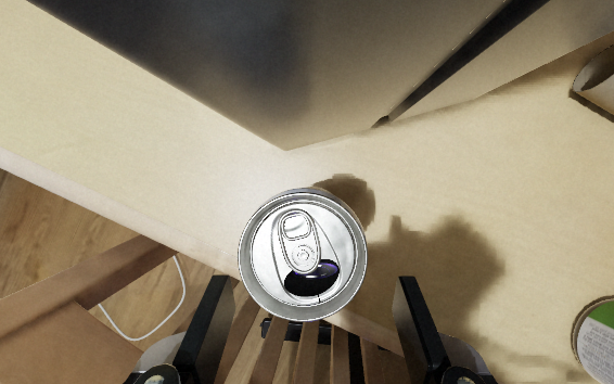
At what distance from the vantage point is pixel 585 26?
10.8cm

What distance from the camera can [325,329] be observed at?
959mm

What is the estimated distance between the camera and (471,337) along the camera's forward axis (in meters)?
0.251

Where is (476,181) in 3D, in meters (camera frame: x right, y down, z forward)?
(0.161, -0.010, 0.247)

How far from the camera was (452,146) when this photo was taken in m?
0.248

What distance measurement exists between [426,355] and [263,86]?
96 mm

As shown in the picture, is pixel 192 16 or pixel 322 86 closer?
pixel 192 16

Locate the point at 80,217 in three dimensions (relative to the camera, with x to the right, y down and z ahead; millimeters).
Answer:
(-866, 98, 1084)

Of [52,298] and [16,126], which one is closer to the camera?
[52,298]

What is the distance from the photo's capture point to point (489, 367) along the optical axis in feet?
0.823

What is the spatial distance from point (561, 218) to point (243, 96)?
0.309 meters

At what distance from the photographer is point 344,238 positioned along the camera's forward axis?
11.4cm

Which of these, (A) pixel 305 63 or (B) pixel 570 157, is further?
(B) pixel 570 157

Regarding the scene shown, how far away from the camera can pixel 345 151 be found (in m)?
0.253

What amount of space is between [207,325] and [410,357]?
0.071 m

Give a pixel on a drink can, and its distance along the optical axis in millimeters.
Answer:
[309, 267], 114 millimeters

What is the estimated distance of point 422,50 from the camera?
88 millimetres

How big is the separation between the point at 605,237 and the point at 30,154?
549mm
